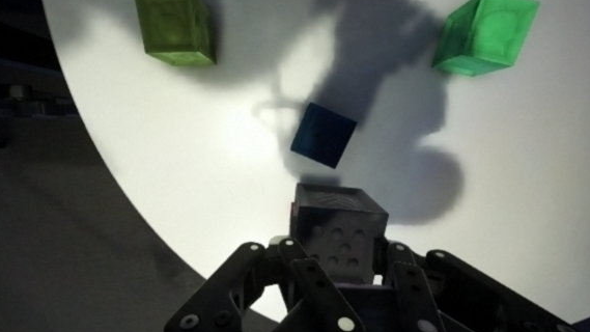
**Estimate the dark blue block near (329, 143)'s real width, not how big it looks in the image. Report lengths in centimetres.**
Just about 5.4 cm.

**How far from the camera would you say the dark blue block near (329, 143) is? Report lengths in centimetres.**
Around 24.6 cm.

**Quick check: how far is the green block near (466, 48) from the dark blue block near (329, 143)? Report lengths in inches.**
Close to 6.2 in.

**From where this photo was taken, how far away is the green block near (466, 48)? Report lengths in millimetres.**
I'd estimate 219 mm.

